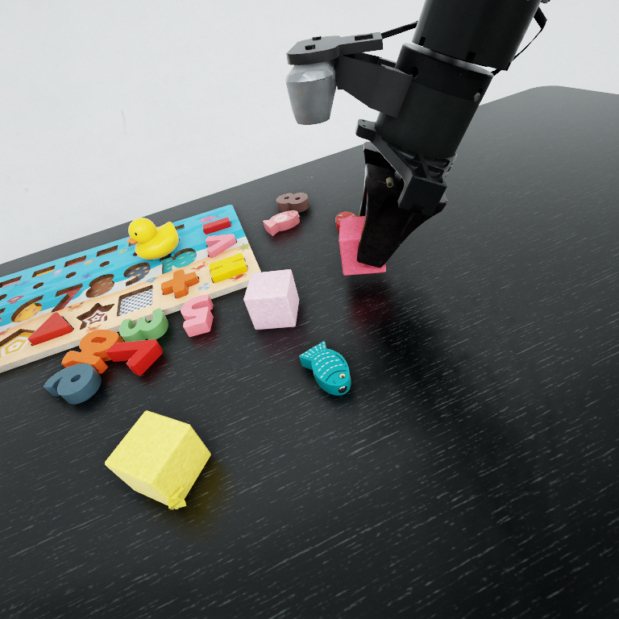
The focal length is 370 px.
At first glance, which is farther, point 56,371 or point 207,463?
point 56,371

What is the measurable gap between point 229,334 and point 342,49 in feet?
0.69

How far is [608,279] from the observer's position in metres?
0.28

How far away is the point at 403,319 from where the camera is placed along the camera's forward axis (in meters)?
0.28

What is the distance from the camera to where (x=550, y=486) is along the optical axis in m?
0.18

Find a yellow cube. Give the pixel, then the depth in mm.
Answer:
(169,456), 194 mm

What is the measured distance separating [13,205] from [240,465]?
0.48 metres

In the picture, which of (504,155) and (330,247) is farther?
(504,155)

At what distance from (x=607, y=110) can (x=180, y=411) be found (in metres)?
0.64

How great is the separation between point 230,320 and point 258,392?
85 mm

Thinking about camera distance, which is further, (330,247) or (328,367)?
(330,247)

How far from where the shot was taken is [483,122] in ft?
1.81

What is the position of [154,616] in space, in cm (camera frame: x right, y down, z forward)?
(-7.1, 14.1, 17.1)

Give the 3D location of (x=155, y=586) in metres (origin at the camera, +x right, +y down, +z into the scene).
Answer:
(-0.075, 0.134, 0.181)

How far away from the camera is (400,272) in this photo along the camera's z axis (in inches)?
12.81

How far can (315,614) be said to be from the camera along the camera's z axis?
0.16 m

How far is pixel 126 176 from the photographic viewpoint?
1.650 feet

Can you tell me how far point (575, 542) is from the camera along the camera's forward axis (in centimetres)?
16.4
